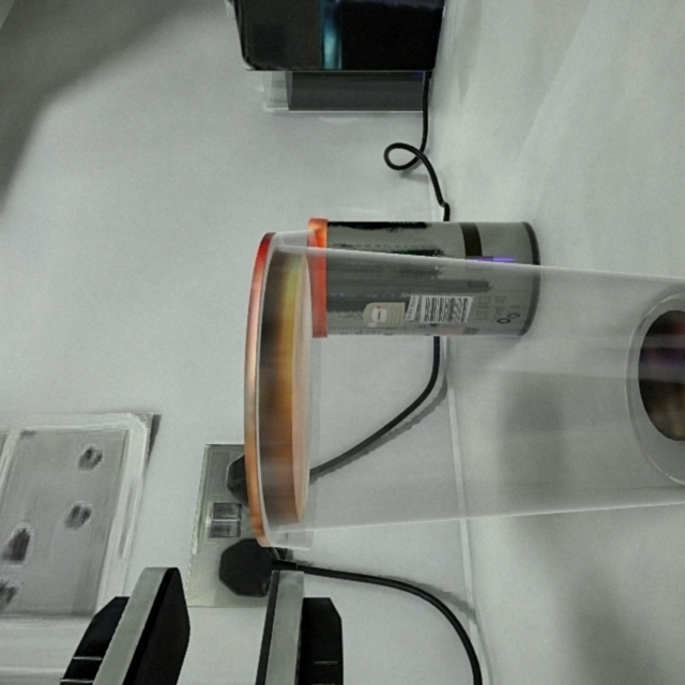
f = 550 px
Move the jaws to point at the clear plastic tub at column 454, row 387: how far each way? [centimeters] Just the number. Use signs: + is left and down.
(-5.2, -2.4)
How far forward until the jaws are level with the clear plastic tub at column 454, row 387? [centimeters] Just the number.
4.3
Looking through the wrist camera, do I go up or down to face pixel column 666, row 622 head-on?
down
What's the image-vertical offset of pixel column 642, row 628 from the gripper's line in the wrist camera? [centimeters] Just the number. Count down as positive.
9.0
